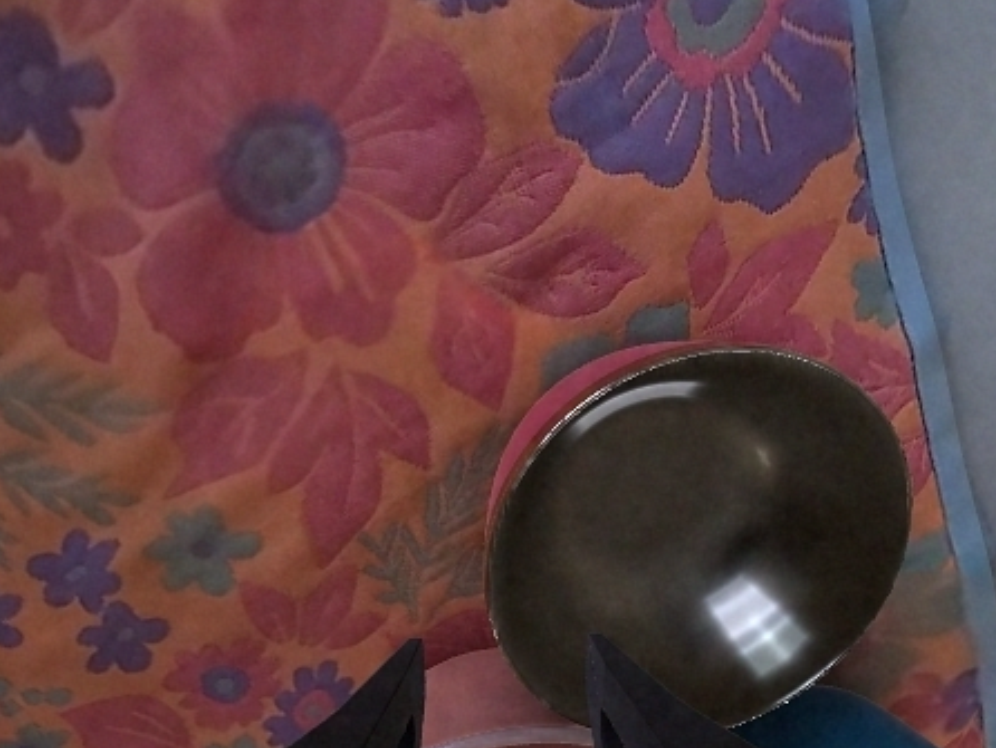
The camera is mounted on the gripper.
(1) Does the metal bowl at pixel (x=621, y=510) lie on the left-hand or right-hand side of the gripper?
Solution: Right
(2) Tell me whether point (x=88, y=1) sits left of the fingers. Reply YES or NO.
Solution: YES
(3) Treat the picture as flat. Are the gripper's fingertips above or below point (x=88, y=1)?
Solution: Below
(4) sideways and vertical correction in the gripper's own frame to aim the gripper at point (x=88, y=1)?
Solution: 10.4 cm to the left; 14.3 cm up
